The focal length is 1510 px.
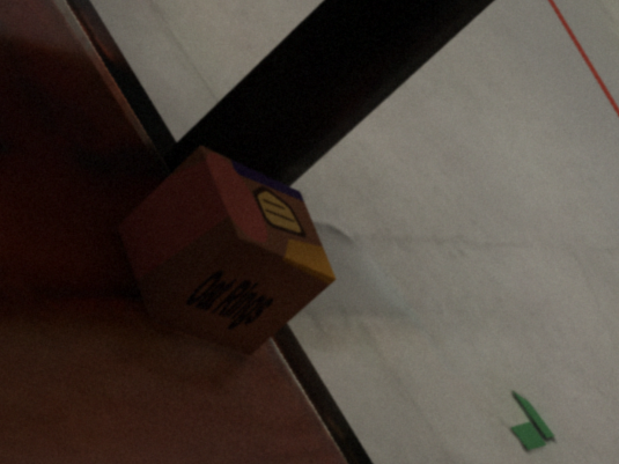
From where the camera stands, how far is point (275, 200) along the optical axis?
0.877 metres

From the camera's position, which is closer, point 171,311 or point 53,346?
point 53,346

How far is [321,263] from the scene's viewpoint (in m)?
0.865

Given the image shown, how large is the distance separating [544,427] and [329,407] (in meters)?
0.401

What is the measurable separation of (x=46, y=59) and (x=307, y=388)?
26.7 cm

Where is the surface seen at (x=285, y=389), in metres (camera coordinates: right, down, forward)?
(-0.015, 0.094, 0.900)

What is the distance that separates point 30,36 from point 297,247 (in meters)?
0.243

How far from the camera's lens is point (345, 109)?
90.7 centimetres

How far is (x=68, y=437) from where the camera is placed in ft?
2.354

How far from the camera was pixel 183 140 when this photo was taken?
0.968 metres

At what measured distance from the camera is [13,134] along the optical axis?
0.867 m

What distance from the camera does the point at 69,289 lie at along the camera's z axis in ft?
2.629

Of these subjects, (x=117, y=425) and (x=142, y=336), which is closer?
(x=117, y=425)

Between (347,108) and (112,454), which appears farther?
(347,108)

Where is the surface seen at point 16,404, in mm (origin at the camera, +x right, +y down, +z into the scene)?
(-137, 81, 706)

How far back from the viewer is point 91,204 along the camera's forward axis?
879 mm

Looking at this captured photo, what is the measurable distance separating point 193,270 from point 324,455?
0.143m
